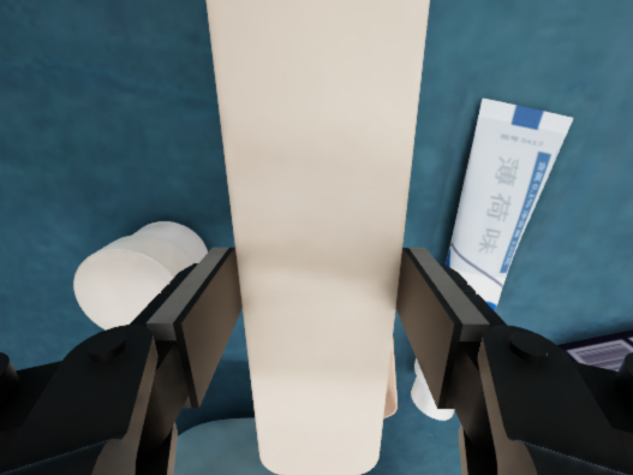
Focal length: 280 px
3D dist the spot at pixel (5, 215) to the spot at pixel (381, 140) = 0.239 m
the spot at pixel (523, 201) depth = 0.156 m
the spot at pixel (5, 215) depth (from camera) = 0.178 m
